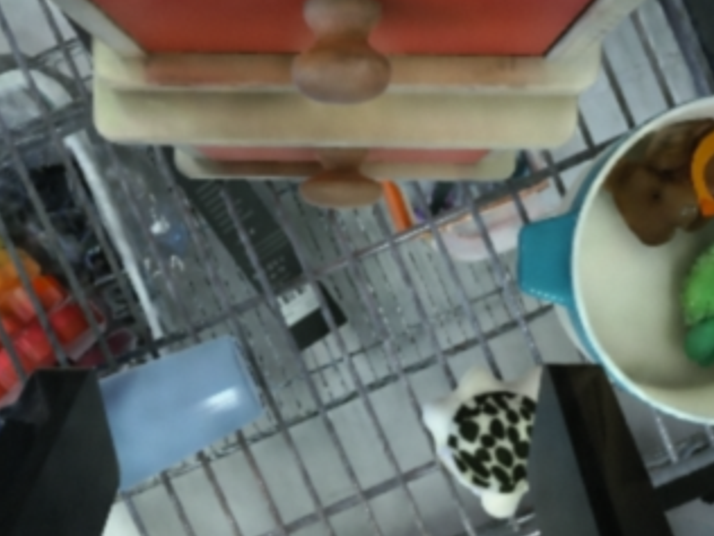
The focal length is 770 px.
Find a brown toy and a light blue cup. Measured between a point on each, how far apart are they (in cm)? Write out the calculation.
Brown toy: pixel (674, 188), depth ≈ 31.5 cm
Light blue cup: pixel (193, 419), depth ≈ 31.3 cm
Difference in the image plane ≈ 21.8 cm
Depth difference = 31.5 - 31.3 = 0.2 cm
Distance = √(difference in the image plane² + depth difference²) = √(21.8² + 0.2²) = 21.8 cm
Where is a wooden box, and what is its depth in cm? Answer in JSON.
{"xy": [312, 150], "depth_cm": 30.2}
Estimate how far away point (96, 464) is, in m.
0.102
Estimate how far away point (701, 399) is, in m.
0.327
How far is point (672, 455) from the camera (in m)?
0.356
